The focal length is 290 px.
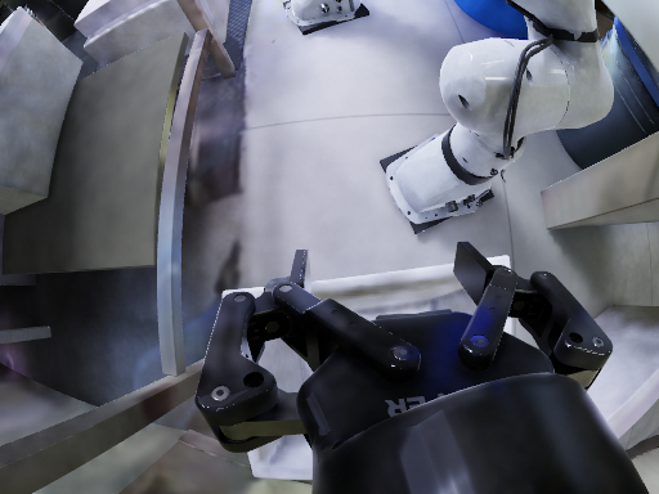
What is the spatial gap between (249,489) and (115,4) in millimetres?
1196

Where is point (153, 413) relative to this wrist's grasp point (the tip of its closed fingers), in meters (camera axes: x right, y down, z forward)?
(-0.258, 0.213, 0.111)

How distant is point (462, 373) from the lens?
0.07 m

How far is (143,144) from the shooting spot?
448mm

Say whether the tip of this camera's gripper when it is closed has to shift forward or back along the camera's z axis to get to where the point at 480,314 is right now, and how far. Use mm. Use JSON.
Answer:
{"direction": "back", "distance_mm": 88}

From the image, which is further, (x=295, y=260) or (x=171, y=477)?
(x=171, y=477)

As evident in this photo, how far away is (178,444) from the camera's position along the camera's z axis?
20.09 inches

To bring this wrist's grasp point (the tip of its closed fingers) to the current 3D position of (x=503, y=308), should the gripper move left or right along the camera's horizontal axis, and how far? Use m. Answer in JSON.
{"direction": "right", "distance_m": 0.029}

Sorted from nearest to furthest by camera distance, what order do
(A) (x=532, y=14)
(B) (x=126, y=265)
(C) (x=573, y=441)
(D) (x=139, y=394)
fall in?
(C) (x=573, y=441)
(A) (x=532, y=14)
(D) (x=139, y=394)
(B) (x=126, y=265)

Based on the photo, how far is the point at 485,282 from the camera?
4.96 inches

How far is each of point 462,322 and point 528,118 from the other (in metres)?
0.26

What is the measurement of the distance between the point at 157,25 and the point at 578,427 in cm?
92.8

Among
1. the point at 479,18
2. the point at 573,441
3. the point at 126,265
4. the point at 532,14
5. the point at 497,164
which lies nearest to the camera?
the point at 573,441

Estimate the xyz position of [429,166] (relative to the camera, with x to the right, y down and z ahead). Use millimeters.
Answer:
(179, -144, 490)

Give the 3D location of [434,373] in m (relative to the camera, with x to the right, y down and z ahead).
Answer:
(0.030, 0.036, 0.075)

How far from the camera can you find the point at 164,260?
407 mm

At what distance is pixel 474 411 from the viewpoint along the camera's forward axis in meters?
0.04

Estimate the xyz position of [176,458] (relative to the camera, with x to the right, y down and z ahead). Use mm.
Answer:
(-334, 463, 459)

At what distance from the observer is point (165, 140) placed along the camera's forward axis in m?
0.46

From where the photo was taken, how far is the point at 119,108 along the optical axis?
0.47m

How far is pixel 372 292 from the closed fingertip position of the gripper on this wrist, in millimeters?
194

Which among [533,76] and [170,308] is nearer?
[533,76]

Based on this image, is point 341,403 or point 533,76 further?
point 533,76

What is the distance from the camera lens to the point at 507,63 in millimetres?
198

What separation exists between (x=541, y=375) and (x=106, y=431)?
360mm

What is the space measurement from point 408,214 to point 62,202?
0.77 metres

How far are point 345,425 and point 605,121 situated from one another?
0.75 m
